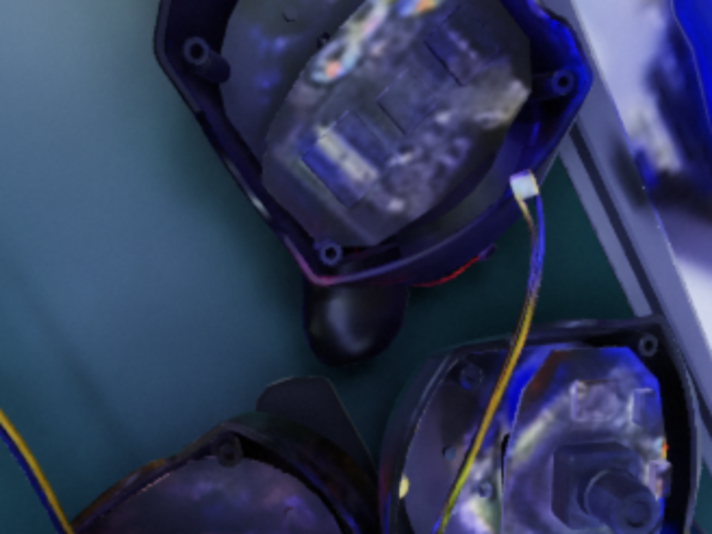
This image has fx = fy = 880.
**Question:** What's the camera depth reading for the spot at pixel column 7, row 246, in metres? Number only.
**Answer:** 0.205

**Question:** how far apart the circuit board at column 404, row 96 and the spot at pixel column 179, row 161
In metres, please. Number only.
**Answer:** 0.058

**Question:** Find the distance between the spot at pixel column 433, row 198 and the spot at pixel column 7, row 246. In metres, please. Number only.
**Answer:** 0.099

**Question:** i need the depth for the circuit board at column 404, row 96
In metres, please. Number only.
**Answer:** 0.191

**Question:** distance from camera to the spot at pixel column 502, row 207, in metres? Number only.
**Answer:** 0.200

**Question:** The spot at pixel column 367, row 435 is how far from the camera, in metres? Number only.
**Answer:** 0.227

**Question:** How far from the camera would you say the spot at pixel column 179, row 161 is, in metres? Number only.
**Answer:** 0.212

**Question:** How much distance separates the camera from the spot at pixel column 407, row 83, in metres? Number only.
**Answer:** 0.191

